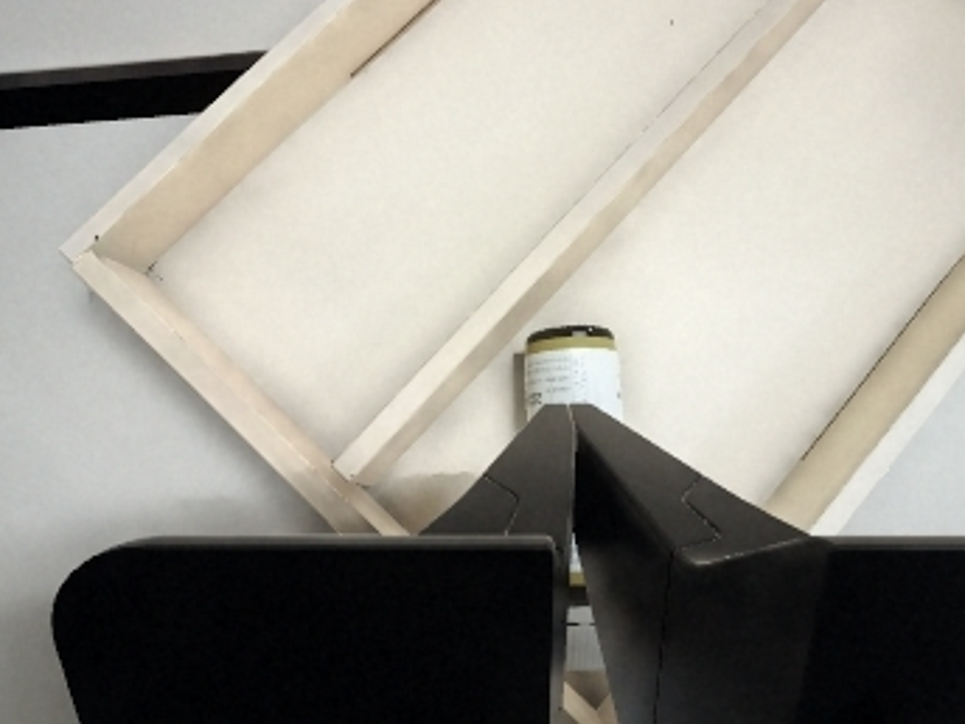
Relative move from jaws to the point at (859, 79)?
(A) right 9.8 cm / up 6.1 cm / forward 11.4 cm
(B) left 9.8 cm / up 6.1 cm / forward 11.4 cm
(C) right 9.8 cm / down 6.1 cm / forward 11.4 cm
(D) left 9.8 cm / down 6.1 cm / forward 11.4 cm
(A) right 9.8 cm / up 6.1 cm / forward 11.4 cm
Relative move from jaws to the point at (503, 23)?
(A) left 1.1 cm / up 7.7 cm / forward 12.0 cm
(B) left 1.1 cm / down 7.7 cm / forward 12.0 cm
(A) left 1.1 cm / up 7.7 cm / forward 12.0 cm
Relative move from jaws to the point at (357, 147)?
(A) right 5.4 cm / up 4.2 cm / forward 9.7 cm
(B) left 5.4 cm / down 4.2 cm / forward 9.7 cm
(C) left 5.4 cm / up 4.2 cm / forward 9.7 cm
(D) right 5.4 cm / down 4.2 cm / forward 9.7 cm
(C) left 5.4 cm / up 4.2 cm / forward 9.7 cm
